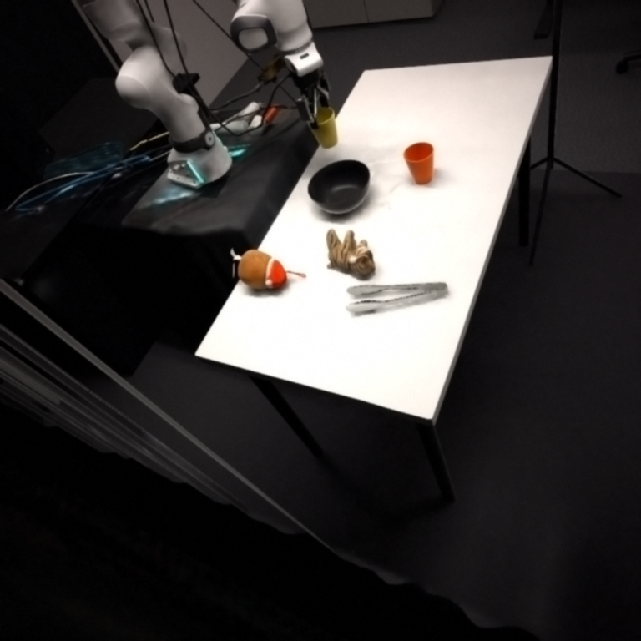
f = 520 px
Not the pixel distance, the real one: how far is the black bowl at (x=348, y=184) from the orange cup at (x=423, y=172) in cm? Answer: roughly 22 cm
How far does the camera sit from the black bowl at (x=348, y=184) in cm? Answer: roughly 145 cm
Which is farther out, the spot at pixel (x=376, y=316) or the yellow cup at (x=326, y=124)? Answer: the yellow cup at (x=326, y=124)
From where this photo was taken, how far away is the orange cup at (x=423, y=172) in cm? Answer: roughly 133 cm
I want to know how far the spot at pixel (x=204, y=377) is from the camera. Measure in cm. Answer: roughly 219 cm
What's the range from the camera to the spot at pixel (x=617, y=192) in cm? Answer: roughly 206 cm
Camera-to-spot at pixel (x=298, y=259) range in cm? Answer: roughly 135 cm
